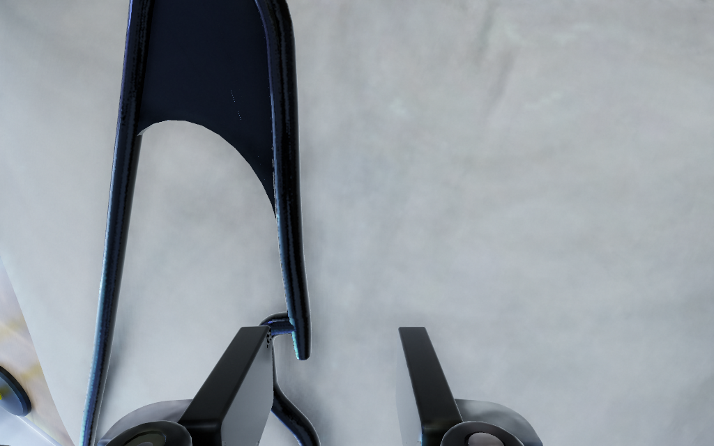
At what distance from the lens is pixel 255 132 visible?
9.7cm

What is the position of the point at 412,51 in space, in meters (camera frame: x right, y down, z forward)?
(0.020, -0.062, 0.143)

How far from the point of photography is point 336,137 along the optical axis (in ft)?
0.451

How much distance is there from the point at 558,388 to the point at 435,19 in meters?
0.140

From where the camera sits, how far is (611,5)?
0.142 m

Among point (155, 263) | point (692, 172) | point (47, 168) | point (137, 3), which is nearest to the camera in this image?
point (137, 3)

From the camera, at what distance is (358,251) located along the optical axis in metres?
0.134

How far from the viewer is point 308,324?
0.115 meters

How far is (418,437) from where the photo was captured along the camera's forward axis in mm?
65

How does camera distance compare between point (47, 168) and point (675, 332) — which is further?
point (47, 168)

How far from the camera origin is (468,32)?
0.479 feet

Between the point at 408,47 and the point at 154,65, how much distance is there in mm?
86

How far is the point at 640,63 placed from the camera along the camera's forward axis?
134mm

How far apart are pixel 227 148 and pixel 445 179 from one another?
8.1cm

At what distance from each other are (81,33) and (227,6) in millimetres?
132

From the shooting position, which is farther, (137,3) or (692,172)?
(692,172)

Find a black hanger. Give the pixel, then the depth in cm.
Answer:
(236, 79), 9.3 cm

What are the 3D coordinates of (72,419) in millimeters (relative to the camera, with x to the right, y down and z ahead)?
(-157, 109, 218)
